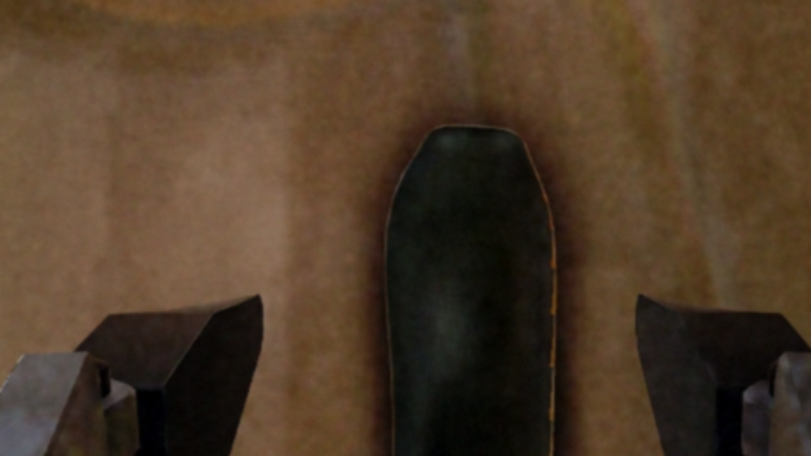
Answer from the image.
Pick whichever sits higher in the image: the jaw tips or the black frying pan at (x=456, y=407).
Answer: The jaw tips
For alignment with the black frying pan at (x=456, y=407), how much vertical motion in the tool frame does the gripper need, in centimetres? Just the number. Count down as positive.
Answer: 2.6
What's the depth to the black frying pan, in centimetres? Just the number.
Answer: 22.5
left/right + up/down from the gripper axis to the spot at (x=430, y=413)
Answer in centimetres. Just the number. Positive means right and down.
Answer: [-0.4, 2.7]
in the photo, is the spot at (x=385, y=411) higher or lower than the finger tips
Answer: Lower
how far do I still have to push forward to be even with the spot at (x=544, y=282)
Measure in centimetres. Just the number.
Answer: 4.5
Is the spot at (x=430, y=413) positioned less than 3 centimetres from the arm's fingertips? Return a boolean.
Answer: False
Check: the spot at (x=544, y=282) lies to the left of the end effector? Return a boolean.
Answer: False
